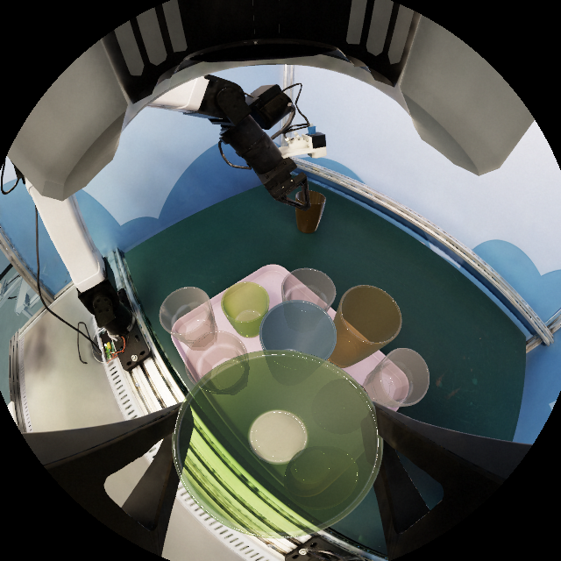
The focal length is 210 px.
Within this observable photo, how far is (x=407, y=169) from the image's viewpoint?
18.30 inches

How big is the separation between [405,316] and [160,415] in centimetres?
45.5

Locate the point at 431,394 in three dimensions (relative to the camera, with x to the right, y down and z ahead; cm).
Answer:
(28.3, 21.4, 27.4)

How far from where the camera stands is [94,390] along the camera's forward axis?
0.816ft

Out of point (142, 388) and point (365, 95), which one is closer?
point (142, 388)

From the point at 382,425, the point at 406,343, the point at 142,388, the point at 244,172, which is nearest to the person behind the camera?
the point at 382,425

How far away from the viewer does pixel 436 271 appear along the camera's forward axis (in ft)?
1.561

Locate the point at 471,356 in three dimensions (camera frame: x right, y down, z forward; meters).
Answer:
(0.440, 0.175, 0.312)

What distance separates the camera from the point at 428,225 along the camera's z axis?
0.468 m

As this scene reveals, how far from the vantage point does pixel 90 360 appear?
285 millimetres

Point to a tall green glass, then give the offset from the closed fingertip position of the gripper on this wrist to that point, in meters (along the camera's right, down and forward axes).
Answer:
[298,454], offset (0.018, 0.095, 0.065)

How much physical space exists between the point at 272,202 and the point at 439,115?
0.683m

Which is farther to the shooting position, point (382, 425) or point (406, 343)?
point (406, 343)

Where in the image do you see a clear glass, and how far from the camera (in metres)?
[188,315], 0.340 metres

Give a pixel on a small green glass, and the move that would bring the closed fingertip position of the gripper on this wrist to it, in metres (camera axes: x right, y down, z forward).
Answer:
(242, 303), offset (-0.066, -0.021, 0.287)

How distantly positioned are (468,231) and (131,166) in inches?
37.95

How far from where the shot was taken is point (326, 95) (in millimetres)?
488

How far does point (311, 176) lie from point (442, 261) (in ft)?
1.911

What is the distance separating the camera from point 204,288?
41.9cm

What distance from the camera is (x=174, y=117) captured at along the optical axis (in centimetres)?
40.1
